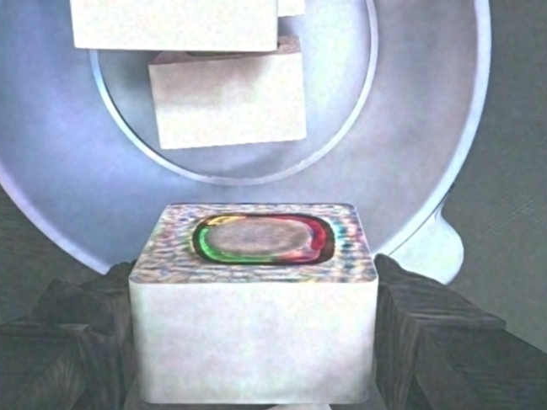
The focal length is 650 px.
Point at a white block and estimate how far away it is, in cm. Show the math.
Pixel: (295, 281)
Edges: (130, 303), (376, 303)
Size in pixels = 376 - 130 = 246 px
True size ≈ 3.7 cm
Distance from the camera = focal length × true size / size in pixels = 650 × 3.7 / 246 = 9.8 cm
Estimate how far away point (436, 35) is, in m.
0.166
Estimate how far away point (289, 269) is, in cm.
9.9
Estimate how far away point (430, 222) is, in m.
0.160
